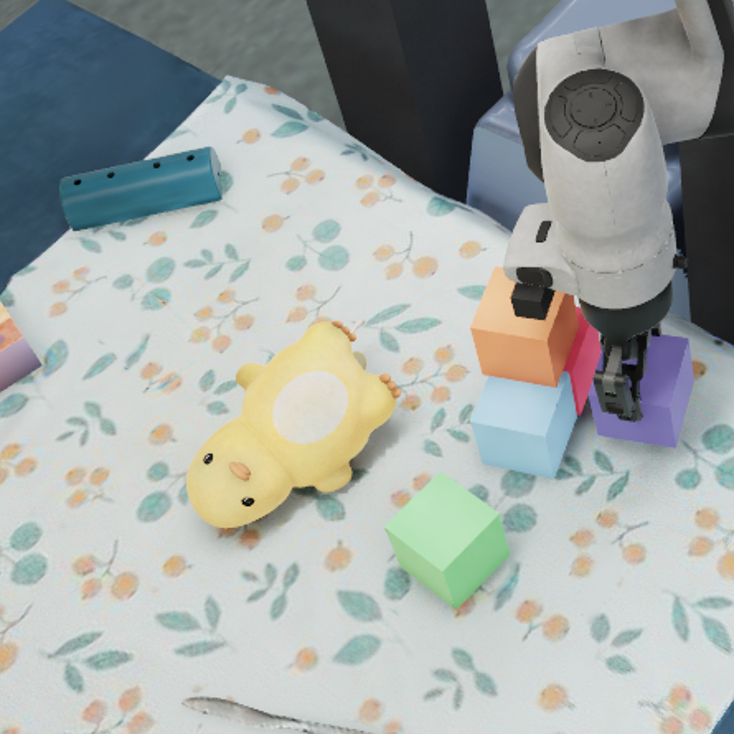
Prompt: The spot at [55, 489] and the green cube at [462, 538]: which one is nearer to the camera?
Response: green cube at [462, 538]

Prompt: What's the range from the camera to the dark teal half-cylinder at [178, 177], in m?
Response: 1.66

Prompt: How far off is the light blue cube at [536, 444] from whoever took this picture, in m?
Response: 1.34

